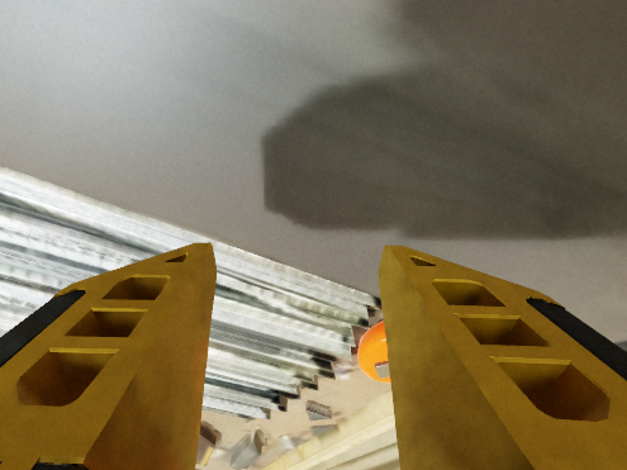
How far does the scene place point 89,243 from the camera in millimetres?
175

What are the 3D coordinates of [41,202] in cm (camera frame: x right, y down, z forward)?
(-14.3, -1.8, 15.2)

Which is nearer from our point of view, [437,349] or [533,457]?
[533,457]

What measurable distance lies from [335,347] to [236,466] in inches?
13.48

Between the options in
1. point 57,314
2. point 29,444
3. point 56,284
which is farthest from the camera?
point 56,284

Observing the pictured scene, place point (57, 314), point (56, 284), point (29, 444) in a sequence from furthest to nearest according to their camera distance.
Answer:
point (56, 284) > point (57, 314) > point (29, 444)

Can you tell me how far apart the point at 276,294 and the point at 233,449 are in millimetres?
372

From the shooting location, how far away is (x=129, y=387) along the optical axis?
0.147 ft

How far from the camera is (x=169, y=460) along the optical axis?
0.205 feet

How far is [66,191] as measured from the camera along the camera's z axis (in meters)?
0.15

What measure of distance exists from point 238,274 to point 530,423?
0.561 feet

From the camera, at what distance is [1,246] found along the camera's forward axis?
0.17 m

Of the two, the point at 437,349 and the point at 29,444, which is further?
the point at 437,349

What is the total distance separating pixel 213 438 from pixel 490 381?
18.25 inches

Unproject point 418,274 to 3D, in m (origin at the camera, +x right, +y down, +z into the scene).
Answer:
(0.022, 0.008, 0.079)

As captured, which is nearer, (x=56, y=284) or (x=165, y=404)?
(x=165, y=404)

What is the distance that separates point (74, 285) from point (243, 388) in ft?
0.90

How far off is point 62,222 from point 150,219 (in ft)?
0.16

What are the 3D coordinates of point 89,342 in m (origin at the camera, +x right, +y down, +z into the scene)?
(-0.036, 0.017, 0.051)

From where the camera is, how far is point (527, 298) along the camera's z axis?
2.82 inches

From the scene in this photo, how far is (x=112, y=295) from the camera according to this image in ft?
0.21

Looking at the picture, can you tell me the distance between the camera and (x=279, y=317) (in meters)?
0.24

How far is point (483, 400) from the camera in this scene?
0.05 m
